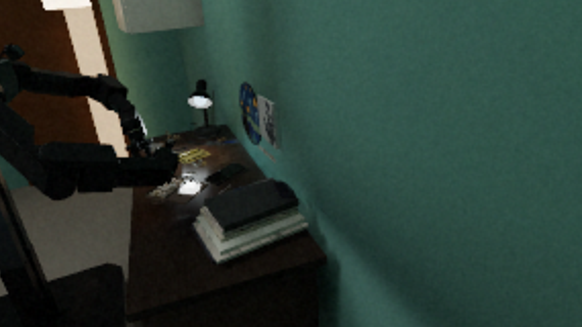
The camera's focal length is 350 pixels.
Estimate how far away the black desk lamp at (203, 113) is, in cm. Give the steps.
Physical span ~ 28.0 cm
Edges: (197, 81), (208, 137)
Apparent span = sqrt((208 - 197)**2 + (137 - 81)**2) = 57 px
Distance = focal length * physical span / apparent span = 350 * 28.0 / 57 = 171.9 cm
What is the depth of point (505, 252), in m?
0.454
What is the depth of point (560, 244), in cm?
38.7
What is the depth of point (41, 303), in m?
1.326
